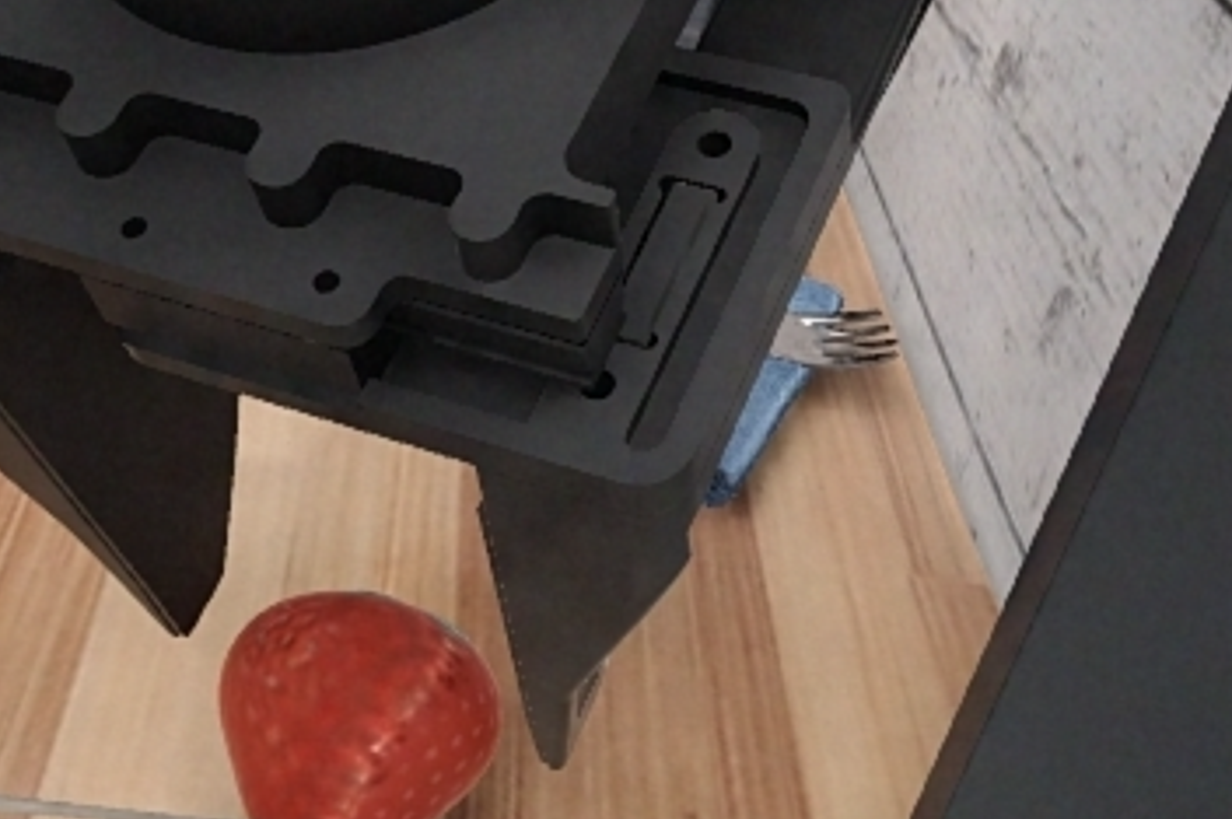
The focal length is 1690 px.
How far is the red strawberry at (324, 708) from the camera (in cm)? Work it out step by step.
Actual size: about 4.0 cm
Edges: (217, 696), (499, 729)
Size in pixels = sqrt((499 - 217)^2 + (729 - 696)^2) = 284 px
Distance from the camera = focal length * actual size / size in pixels = 1690 * 4.0 / 284 = 23.8 cm
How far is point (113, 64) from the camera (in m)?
0.156
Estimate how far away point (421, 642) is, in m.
0.236
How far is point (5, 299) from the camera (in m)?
0.189
